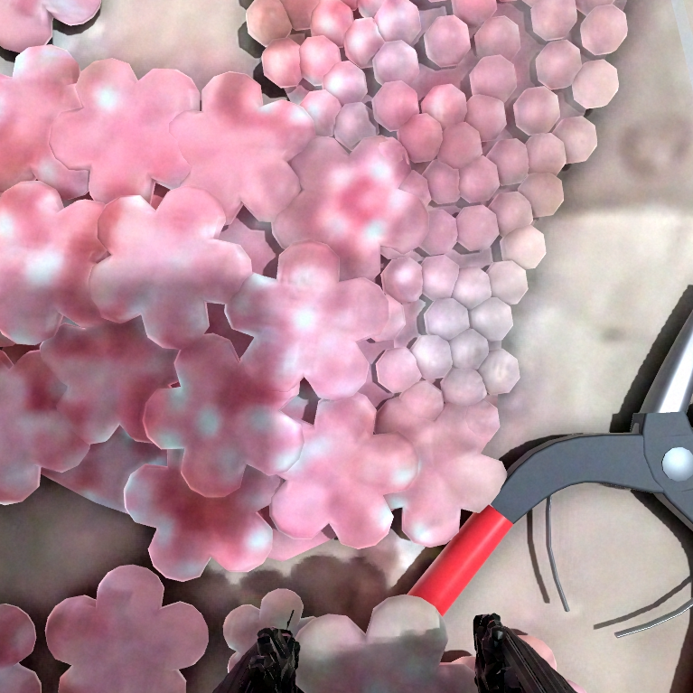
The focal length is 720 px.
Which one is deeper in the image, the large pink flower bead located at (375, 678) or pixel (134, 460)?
pixel (134, 460)

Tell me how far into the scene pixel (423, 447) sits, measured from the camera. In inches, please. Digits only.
4.9

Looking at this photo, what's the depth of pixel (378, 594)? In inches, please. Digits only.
5.1

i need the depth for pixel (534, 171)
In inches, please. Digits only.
5.0

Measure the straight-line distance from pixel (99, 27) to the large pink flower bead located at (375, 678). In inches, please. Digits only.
4.8

